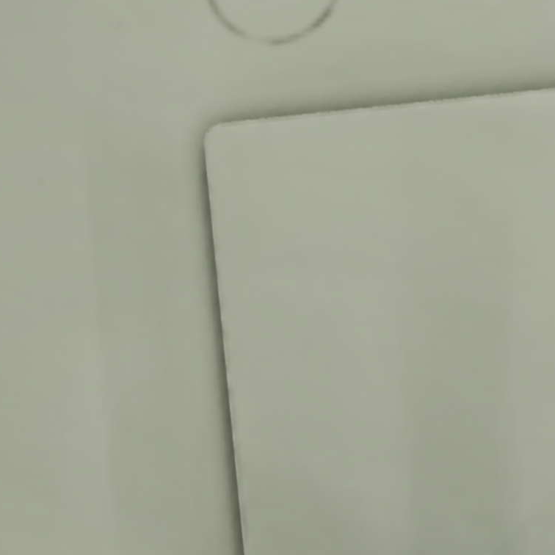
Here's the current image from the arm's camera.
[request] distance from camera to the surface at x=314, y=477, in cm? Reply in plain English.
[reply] About 14.0 cm.
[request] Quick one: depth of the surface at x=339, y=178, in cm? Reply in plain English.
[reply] 14.6 cm or so.
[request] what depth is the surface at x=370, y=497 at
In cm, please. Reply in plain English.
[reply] Around 13.9 cm.
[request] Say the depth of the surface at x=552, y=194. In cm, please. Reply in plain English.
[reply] I'd estimate 14.4 cm.
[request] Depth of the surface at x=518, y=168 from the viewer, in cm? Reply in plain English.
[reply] 14.4 cm from the camera.
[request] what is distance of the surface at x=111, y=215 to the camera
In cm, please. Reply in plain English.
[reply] Somewhere near 16.1 cm.
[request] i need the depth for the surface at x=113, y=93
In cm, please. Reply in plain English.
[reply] It's about 16.4 cm away.
